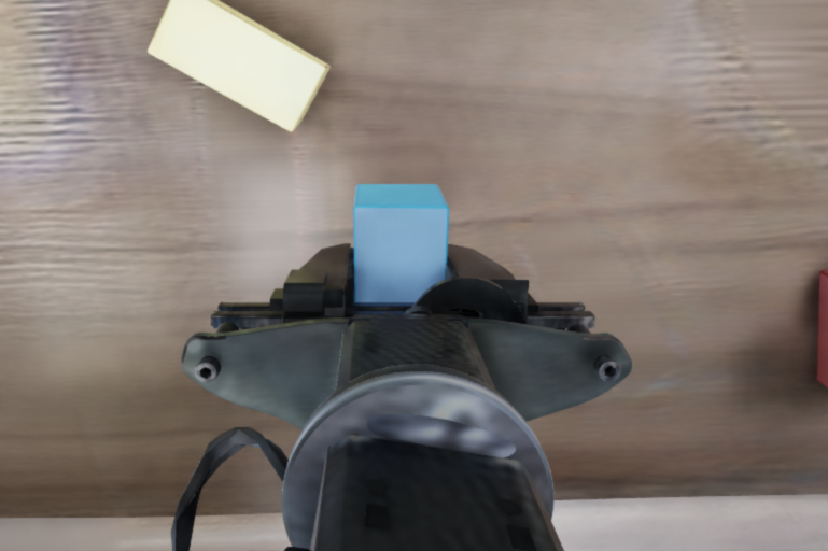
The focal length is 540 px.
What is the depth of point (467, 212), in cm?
24.8
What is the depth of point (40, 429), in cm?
27.3
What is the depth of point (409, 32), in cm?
22.7
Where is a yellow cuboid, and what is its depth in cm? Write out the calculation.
Pixel: (190, 29)
Opposite edges: (163, 15), (313, 98)
Span in pixels = √((313 − 163)² + (98 − 15)²) = 171 px
Physical span ≈ 6.2 cm
Depth = focal length × physical span ÷ span in pixels = 540 × 6.2 ÷ 171 = 19.6 cm
